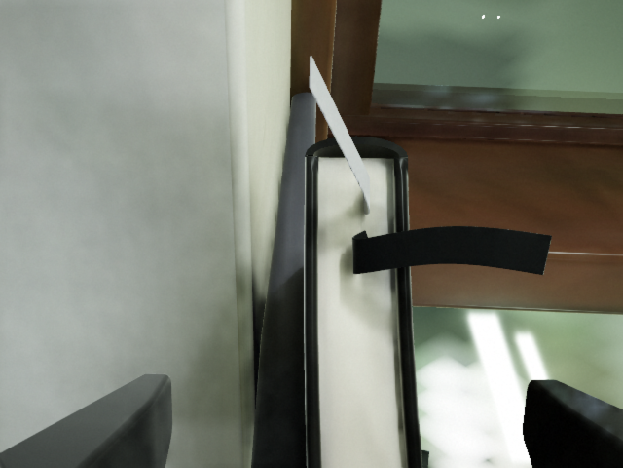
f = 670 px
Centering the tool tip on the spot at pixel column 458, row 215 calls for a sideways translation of 5.6 cm to the right.
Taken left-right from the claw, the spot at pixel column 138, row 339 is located 4.1 cm to the left.
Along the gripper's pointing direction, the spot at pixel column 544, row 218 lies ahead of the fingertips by 16.2 cm.
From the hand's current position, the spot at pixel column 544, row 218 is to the right.
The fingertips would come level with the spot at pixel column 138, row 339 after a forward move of 3.1 cm.
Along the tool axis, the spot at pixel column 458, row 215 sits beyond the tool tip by 16.3 cm.
